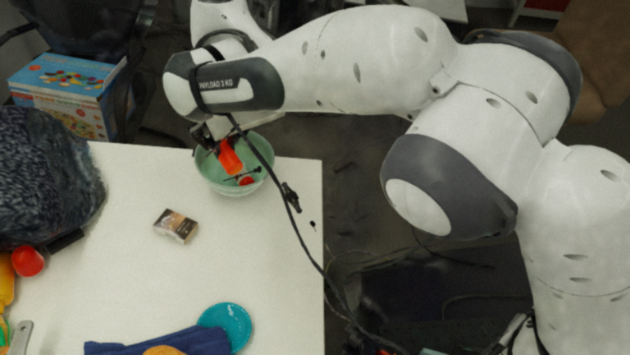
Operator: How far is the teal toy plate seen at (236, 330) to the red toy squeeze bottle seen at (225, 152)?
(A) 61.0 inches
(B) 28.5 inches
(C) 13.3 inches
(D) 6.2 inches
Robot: C
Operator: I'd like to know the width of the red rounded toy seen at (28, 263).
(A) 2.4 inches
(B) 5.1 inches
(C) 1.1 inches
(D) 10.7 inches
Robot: A
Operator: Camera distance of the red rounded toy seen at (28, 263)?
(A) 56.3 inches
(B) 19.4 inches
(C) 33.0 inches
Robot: C
